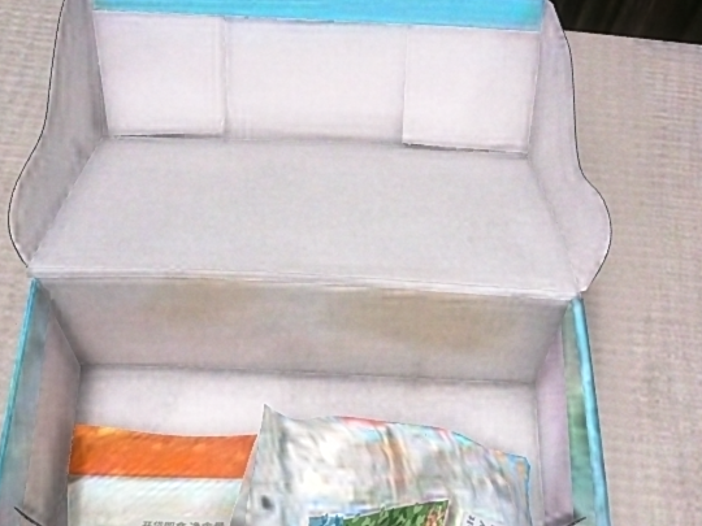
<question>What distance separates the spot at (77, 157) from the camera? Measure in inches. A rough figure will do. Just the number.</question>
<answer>23</answer>
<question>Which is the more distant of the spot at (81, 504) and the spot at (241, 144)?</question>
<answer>spot at (241, 144)</answer>
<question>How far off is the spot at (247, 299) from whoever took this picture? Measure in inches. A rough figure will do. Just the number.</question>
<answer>20</answer>
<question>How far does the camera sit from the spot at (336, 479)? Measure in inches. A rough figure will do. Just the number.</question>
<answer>19</answer>
